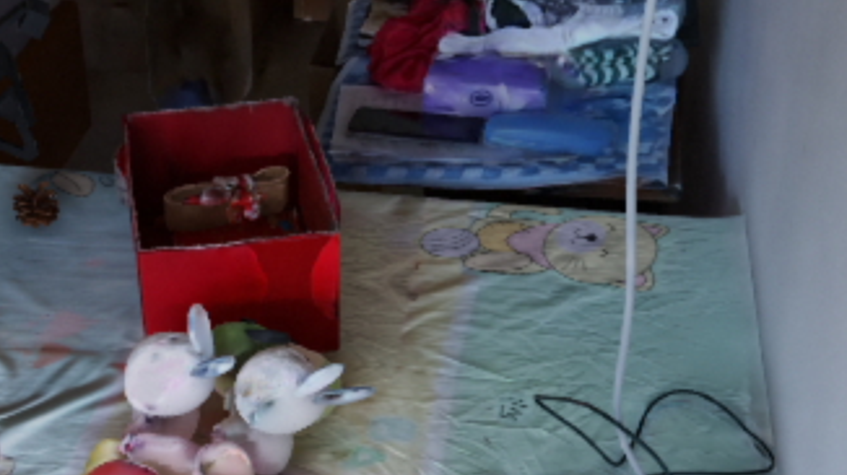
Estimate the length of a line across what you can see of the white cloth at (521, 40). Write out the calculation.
Actual size ≈ 21.2 cm
Edge pixels: (444, 35), (620, 47)
Size in pixels = √((620 - 444)² + (47 - 35)²) = 176 px
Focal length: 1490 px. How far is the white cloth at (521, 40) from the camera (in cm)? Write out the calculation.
Depth = focal length · actual size / size in pixels = 1490 · 21.2 / 176 = 179.5 cm
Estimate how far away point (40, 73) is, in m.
3.083
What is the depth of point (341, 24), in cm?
248.3
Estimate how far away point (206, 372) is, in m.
1.156
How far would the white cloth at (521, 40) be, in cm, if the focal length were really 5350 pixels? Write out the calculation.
Depth = focal length · actual size / size in pixels = 5350 · 21.2 / 176 = 644.4 cm
